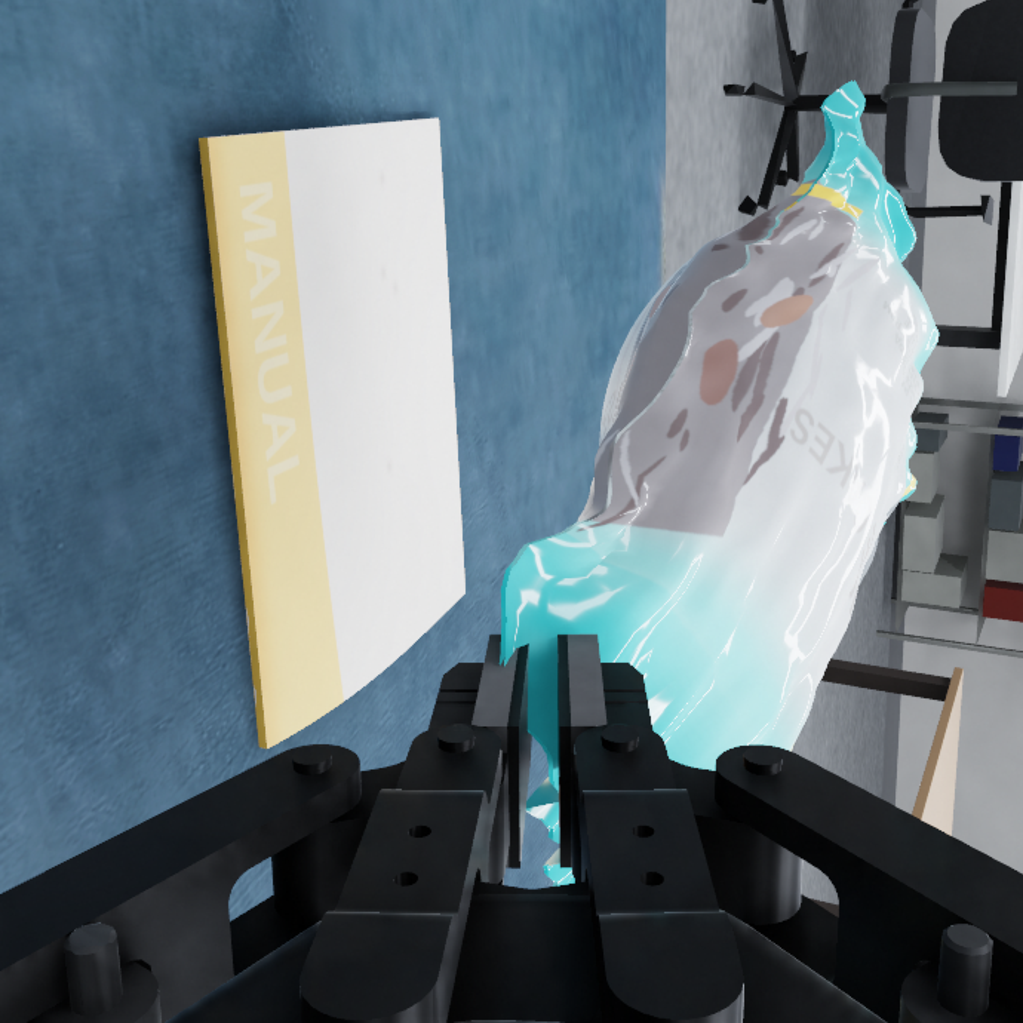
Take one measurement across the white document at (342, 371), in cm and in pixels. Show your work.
Real size ≈ 20.7 cm
Endpoints: (318, 127), (373, 678)
Size in the image = sqrt((373 - 318)^2 + (678 - 127)^2) = 554 px
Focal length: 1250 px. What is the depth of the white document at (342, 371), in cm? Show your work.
Distance from the camera = focal length * real size / size in the image = 1250 * 20.7 / 554 = 46.7 cm
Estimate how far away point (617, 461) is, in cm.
24.9
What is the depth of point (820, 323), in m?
0.294
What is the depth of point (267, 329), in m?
0.413
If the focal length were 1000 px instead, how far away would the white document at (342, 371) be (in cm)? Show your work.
Distance from the camera = focal length * real size / size in the image = 1000 * 20.7 / 554 = 37.4 cm
